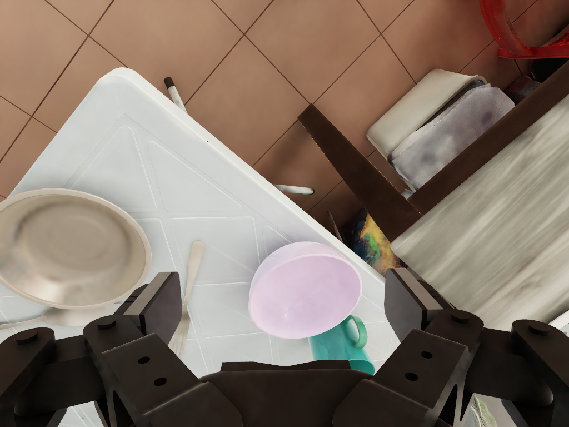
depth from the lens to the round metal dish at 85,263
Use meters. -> ~0.435 m
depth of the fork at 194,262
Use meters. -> ~0.463 m
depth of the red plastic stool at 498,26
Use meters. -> ~1.018 m
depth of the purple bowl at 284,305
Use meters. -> ~0.513 m
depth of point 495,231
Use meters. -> ~0.550 m
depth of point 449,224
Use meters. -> ~0.524 m
